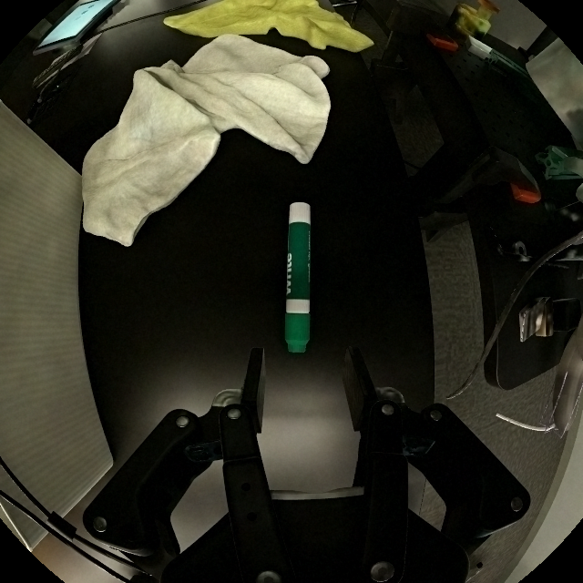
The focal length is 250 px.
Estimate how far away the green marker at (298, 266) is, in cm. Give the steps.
True size ≈ 9.3 cm
Edge pixels: (297, 314), (300, 202)
Size in the image = √((300 − 297)² + (314 − 202)²) = 112 px
Depth = focal length × true size ÷ size in the image = 250 × 9.3 ÷ 112 = 20.8 cm
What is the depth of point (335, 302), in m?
0.218
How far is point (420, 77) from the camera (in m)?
0.190
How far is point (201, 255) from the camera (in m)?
0.220
